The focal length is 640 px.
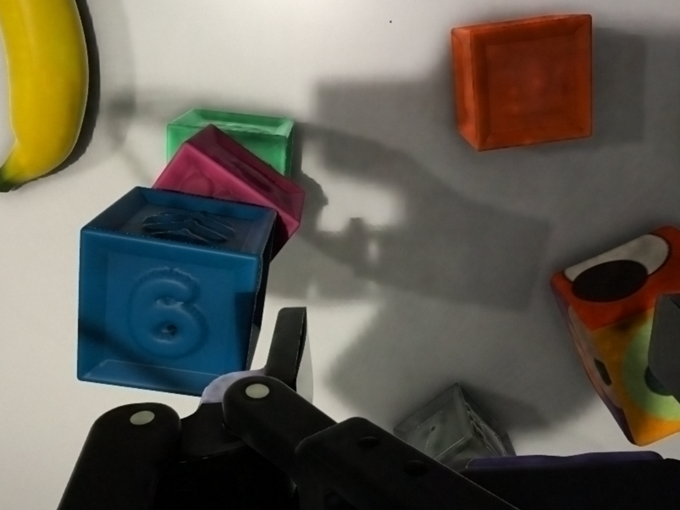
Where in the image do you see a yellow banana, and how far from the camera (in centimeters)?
(42, 80), 30.2 centimeters

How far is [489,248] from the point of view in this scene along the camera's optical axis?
0.37m

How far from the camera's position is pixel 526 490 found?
0.292ft

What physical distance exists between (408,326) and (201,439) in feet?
0.93

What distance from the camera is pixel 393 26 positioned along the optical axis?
12.78 inches

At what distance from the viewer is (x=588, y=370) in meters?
0.36

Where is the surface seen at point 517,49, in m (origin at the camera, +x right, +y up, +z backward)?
(0.079, 0.091, -0.280)

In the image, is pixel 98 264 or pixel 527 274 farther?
pixel 527 274

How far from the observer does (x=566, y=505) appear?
3.38 inches

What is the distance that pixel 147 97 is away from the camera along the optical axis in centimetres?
33.8

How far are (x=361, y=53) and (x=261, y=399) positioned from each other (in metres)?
0.26

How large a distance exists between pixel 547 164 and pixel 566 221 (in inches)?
1.42

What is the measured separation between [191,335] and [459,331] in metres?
0.21

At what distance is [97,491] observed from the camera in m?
0.09

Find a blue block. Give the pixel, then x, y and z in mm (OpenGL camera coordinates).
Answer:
(148,283), at (-60, -9, -201)

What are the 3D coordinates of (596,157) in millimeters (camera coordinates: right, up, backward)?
(142, 54, -347)

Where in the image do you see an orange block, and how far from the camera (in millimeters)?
(499, 61), 282 millimeters

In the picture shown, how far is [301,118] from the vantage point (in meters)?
0.34

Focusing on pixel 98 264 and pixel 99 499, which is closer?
pixel 99 499

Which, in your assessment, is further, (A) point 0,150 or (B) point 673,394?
(A) point 0,150
